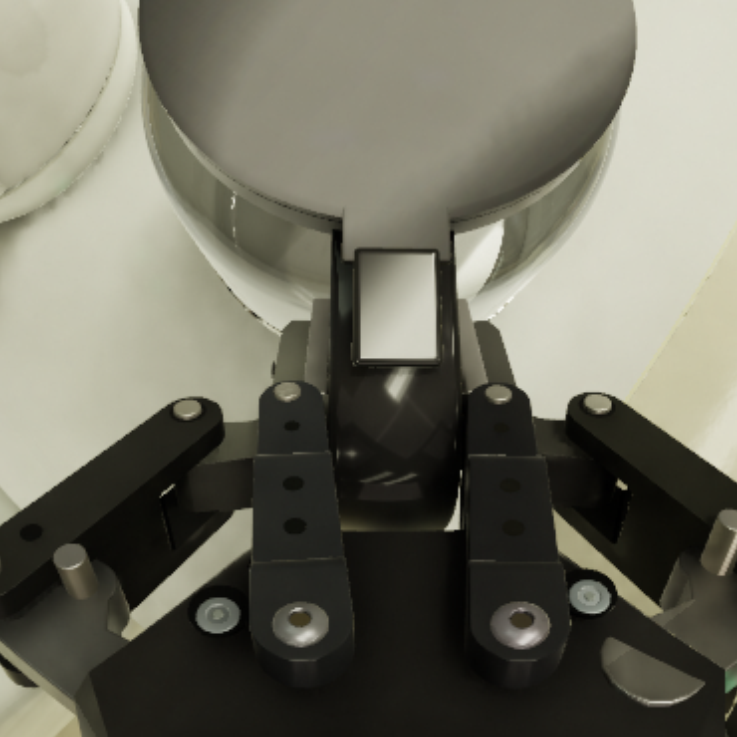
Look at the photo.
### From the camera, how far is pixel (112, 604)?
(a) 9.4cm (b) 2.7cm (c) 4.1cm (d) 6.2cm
(a) 9.4cm

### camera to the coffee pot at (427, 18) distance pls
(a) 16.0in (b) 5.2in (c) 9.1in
(b) 5.2in

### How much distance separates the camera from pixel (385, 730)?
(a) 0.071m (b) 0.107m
(a) 0.071m

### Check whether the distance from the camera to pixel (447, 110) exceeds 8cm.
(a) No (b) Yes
(b) Yes

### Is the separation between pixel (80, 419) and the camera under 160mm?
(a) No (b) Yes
(a) No

